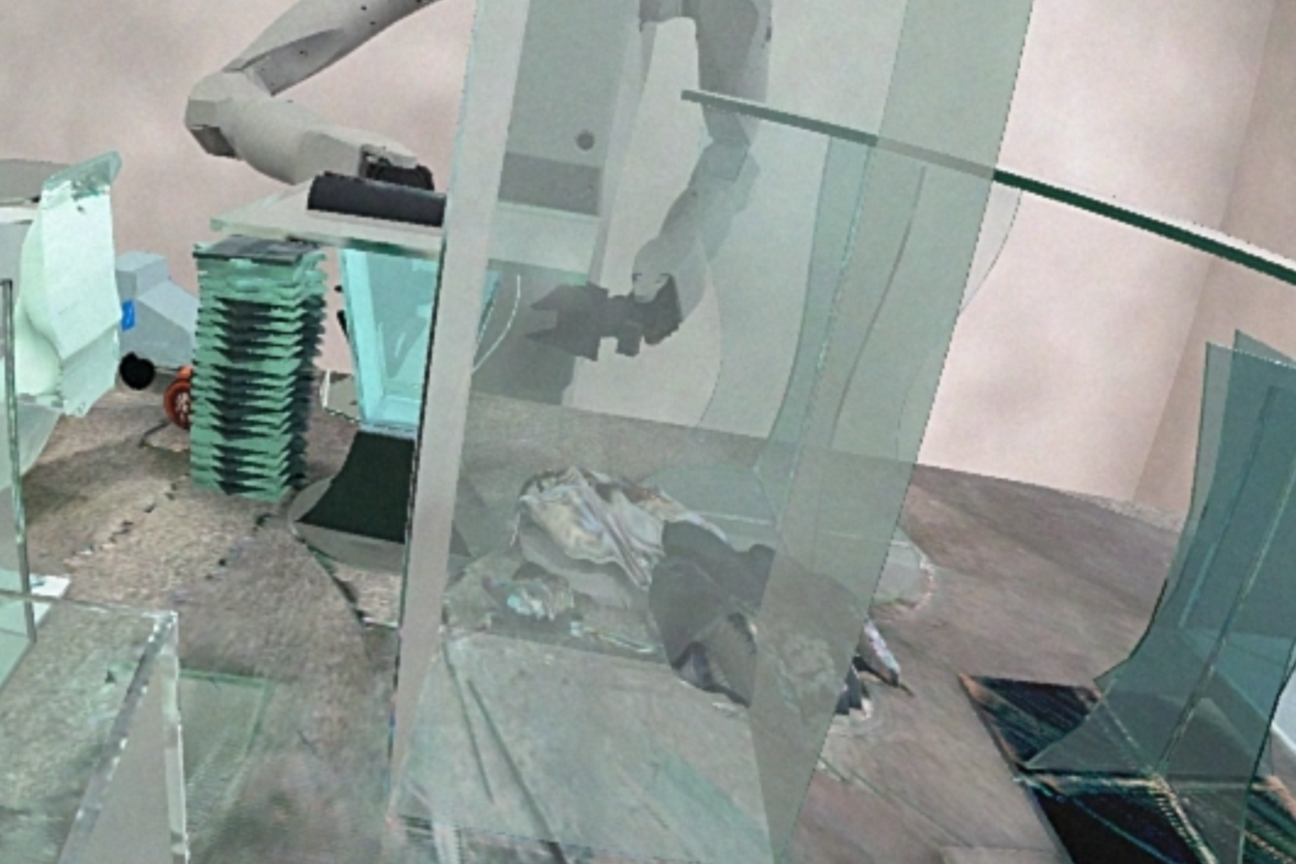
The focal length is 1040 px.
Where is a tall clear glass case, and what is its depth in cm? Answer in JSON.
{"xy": [611, 655], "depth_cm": 55.8}
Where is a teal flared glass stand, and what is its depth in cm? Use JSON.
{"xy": [1153, 745], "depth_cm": 74.5}
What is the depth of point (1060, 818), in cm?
70.3
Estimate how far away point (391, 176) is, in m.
1.104
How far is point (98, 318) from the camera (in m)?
0.746
